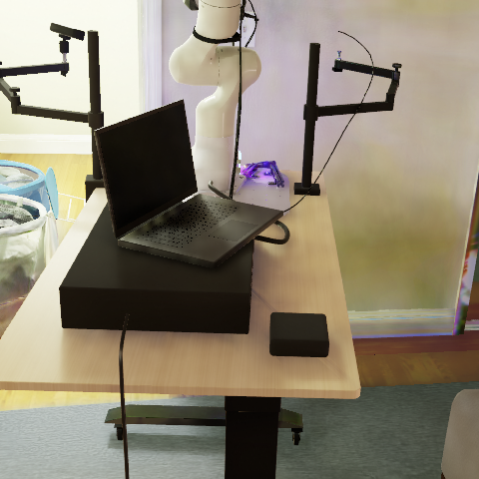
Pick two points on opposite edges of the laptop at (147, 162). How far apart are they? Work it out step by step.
Real span: about 22.6 cm
Edges: (138, 114), (158, 214)
Span in pixels = sqrt((158 - 138)^2 + (214 - 114)^2) = 102 px
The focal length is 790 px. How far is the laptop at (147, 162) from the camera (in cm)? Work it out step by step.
Distance = focal length * real span / span in pixels = 790 * 22.6 / 102 = 175.0 cm
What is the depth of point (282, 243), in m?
1.911
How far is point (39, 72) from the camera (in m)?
2.457
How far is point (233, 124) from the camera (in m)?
2.257
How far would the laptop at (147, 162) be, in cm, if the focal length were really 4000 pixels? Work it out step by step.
Distance = focal length * real span / span in pixels = 4000 * 22.6 / 102 = 886.3 cm
